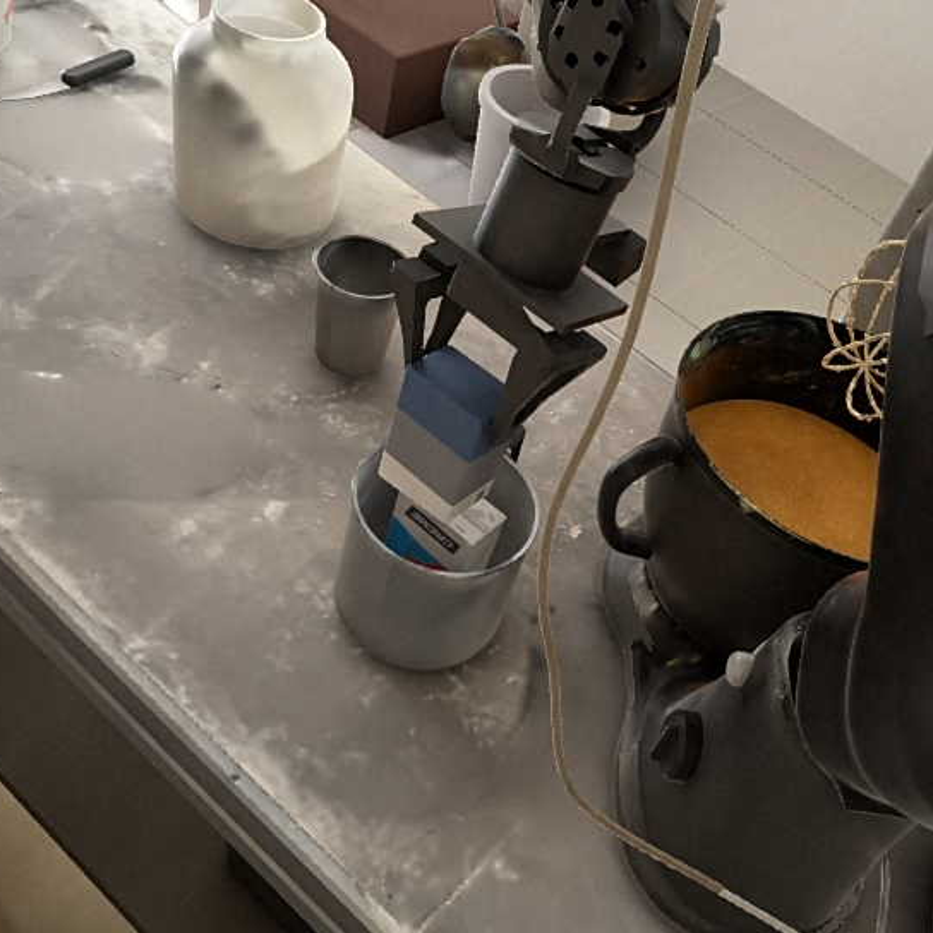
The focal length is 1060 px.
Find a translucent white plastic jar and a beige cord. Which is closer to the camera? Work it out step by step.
Translucent white plastic jar: pixel (228, 174), depth ≈ 91.2 cm
Beige cord: pixel (685, 103), depth ≈ 26.0 cm
Depths: 26.0 < 91.2
Closer to the camera: beige cord
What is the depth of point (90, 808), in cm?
103.7
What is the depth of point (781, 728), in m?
0.552
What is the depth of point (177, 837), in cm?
104.1
